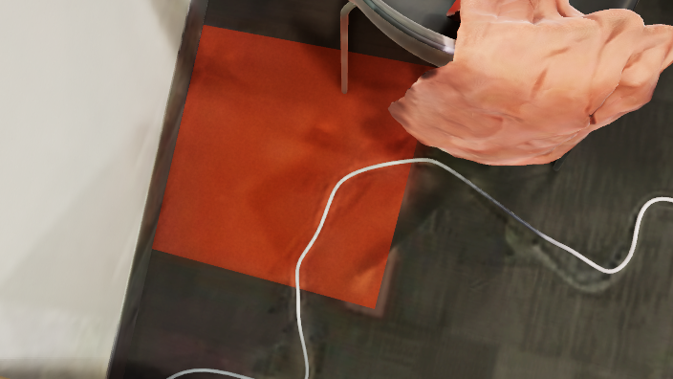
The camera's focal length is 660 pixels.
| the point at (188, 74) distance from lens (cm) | 165.3 |
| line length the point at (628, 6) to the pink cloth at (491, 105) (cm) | 41.9 |
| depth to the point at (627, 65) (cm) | 76.2 |
